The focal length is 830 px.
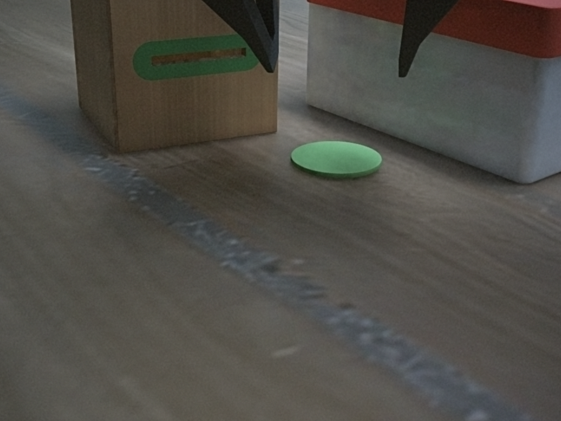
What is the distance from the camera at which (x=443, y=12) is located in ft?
1.033

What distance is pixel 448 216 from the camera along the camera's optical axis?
1.139 ft

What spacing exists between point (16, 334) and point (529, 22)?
0.240m

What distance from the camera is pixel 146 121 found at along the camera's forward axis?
404mm

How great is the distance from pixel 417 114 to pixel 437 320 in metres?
0.168

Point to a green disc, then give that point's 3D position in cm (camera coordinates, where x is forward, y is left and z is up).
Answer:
(329, 164), at (39.0, -2.3, 2.2)

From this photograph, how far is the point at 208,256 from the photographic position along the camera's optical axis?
0.311m

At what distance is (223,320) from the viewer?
0.888 feet

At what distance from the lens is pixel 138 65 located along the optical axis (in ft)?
1.284

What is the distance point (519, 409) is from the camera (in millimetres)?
232

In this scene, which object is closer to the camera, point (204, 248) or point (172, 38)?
point (204, 248)

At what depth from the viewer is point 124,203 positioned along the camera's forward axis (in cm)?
35.3

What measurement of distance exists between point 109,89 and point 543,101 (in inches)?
7.89

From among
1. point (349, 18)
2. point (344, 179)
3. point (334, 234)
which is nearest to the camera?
point (334, 234)

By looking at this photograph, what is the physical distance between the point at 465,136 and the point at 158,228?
15.7 cm

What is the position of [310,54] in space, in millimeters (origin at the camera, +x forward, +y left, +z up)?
(470, -17, 88)

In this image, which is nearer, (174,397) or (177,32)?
(174,397)

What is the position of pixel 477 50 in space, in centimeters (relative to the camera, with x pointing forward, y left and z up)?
(37.9, -8.9, 7.3)
